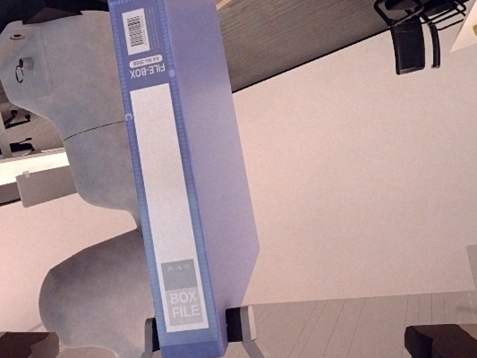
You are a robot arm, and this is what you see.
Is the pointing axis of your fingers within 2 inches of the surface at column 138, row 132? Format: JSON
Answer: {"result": false}
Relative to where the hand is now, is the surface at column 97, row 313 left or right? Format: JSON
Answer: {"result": "left"}
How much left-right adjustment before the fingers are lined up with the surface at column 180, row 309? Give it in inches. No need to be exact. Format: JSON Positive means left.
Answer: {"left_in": 1}
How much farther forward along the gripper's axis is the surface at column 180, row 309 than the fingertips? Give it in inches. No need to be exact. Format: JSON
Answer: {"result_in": 5}
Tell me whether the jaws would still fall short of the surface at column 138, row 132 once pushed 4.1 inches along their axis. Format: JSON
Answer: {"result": true}
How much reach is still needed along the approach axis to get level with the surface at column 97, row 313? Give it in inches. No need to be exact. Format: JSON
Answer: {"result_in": 13}
